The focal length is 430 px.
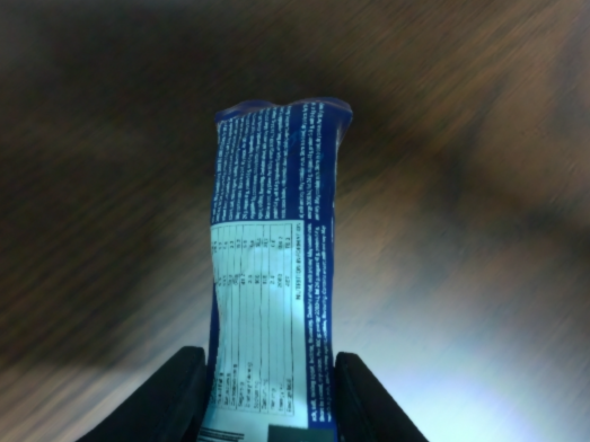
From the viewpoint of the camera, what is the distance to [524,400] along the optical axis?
193 millimetres

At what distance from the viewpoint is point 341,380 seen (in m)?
0.080

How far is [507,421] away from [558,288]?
0.205ft

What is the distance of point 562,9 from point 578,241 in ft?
0.372

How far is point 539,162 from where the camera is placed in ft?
0.681

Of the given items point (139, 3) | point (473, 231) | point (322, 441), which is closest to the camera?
point (322, 441)

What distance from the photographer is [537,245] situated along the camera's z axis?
0.665 feet

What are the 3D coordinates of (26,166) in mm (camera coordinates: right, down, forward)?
(-104, -21, 159)

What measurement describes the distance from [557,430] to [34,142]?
0.247m

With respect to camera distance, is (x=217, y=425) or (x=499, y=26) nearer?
(x=217, y=425)

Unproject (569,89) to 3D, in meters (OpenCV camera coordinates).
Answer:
(0.130, -0.063, 0.215)

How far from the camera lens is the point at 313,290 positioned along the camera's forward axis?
8.9 centimetres

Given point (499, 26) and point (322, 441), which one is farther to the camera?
point (499, 26)

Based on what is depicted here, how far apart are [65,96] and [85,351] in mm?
100

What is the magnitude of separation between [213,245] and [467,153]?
5.70 inches

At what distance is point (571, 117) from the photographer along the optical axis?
0.214 m

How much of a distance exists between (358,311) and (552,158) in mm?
117

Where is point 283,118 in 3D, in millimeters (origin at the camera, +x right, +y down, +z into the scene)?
(-3, -26, 108)

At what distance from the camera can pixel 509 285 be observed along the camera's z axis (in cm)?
19.7

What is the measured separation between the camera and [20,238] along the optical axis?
15.6 cm

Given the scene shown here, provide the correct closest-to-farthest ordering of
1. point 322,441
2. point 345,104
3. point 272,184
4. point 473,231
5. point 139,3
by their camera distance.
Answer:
point 322,441
point 272,184
point 345,104
point 139,3
point 473,231

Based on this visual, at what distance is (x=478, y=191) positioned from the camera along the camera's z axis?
19.9 cm

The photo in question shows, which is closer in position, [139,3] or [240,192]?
[240,192]
